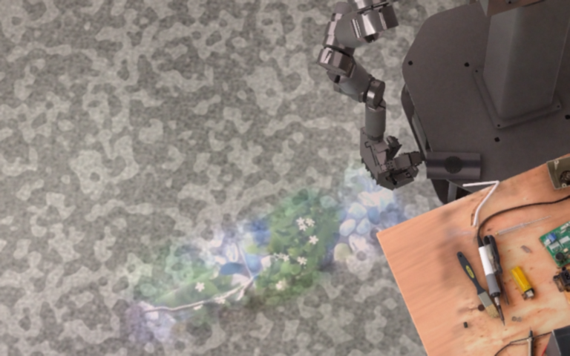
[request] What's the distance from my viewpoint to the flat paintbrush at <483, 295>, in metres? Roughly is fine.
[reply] 4.0
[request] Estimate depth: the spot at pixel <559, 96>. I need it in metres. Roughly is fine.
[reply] 4.6
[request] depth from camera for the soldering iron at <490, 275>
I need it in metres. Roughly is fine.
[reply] 4.0
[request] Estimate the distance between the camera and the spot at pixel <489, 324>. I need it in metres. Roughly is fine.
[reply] 4.0
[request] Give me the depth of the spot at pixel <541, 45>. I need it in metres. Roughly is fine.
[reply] 4.2
